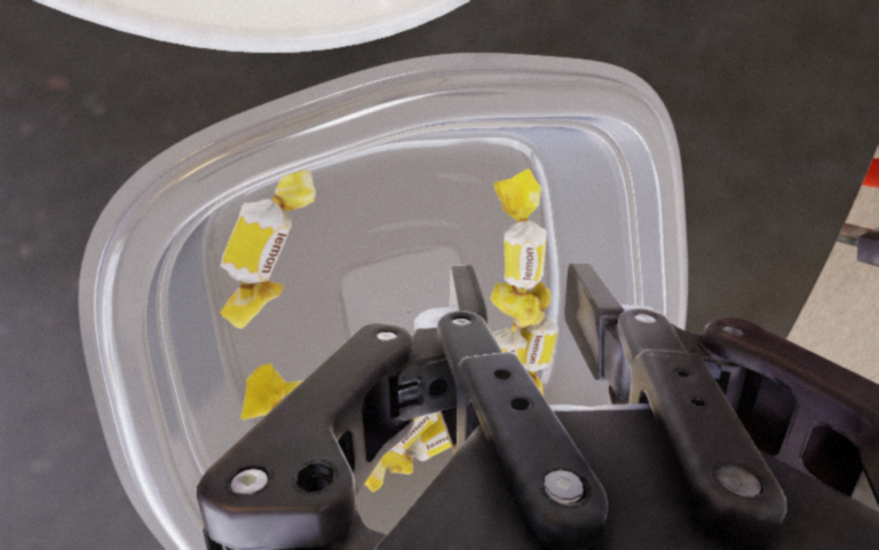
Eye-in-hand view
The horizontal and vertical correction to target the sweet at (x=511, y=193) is 0.0cm to the left and 2.8cm up.
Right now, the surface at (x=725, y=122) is 12.5cm from the gripper tips.
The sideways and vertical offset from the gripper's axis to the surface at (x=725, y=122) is 9.6cm to the right and 4.7cm up.
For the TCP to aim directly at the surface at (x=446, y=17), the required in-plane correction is 2.4cm to the left and 8.4cm up.
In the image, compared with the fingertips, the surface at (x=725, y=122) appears higher.
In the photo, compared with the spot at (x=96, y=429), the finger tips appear higher.
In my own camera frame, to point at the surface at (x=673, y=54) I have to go up.
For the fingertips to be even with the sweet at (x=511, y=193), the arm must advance 2.4cm.
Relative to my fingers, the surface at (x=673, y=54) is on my right.
